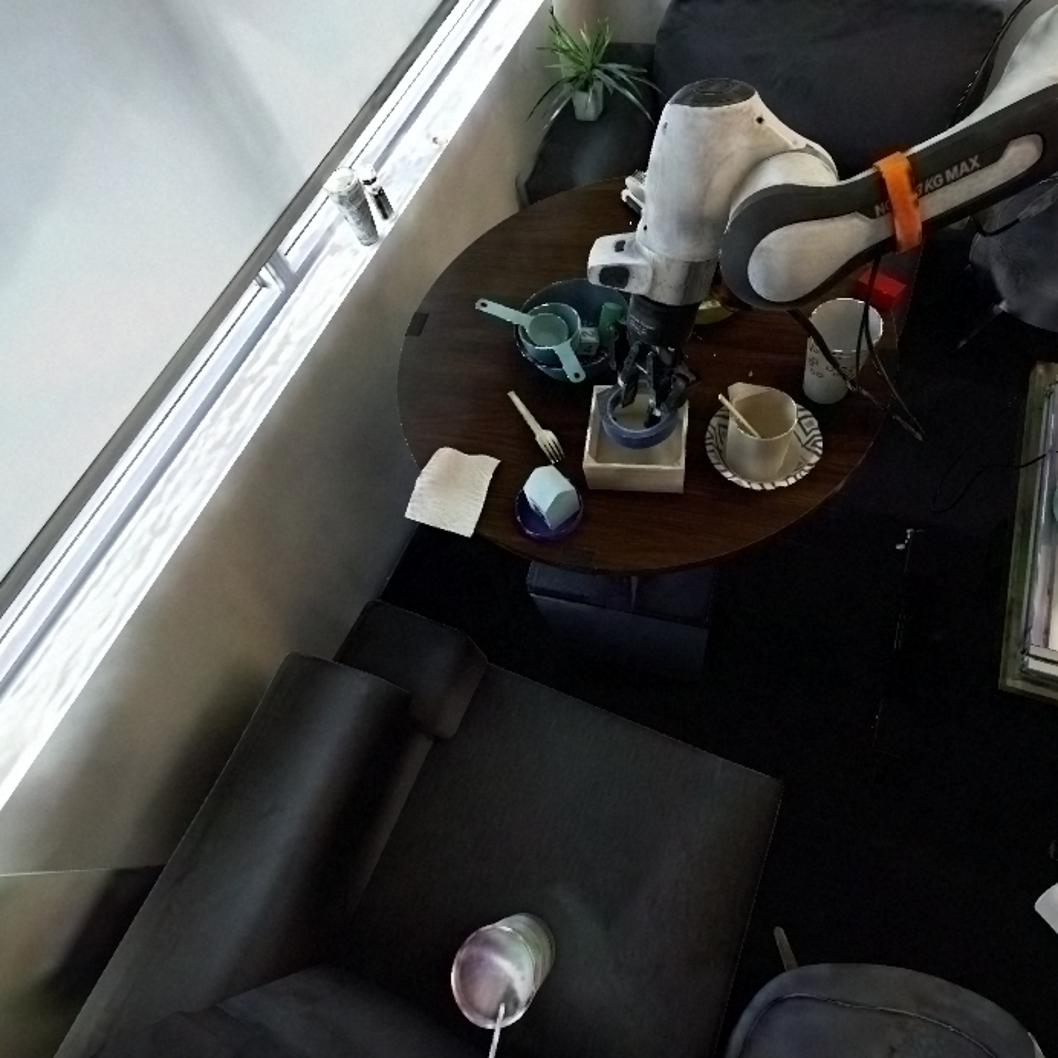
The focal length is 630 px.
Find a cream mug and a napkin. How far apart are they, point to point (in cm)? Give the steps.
Cream mug: pixel (746, 453), depth ≈ 79.0 cm
Napkin: pixel (434, 497), depth ≈ 90.9 cm
Difference in the image plane ≈ 42.2 cm
Depth difference = 90.9 - 79.0 = 11.9 cm
Straight-line distance = sqrt(difference in the image plane^2 + depth difference^2) = sqrt(42.2^2 + 11.9^2) = 43.8 cm
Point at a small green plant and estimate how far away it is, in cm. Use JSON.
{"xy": [590, 106], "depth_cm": 192.1}
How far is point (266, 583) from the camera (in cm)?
141.9
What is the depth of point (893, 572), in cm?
180.3
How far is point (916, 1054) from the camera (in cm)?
105.6
